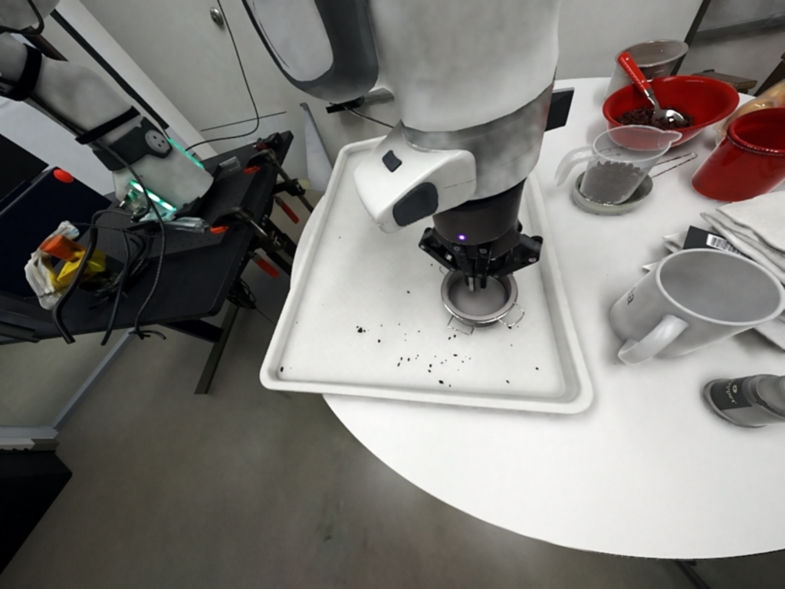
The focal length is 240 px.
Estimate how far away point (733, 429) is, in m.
0.236
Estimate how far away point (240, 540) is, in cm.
92.5
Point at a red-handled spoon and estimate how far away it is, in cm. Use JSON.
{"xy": [635, 74], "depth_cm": 42.8}
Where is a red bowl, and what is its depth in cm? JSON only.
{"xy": [700, 103], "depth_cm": 40.5}
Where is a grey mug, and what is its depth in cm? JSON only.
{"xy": [665, 318], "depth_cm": 23.0}
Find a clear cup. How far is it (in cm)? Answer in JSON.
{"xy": [612, 176], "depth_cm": 34.5}
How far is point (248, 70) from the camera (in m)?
1.349
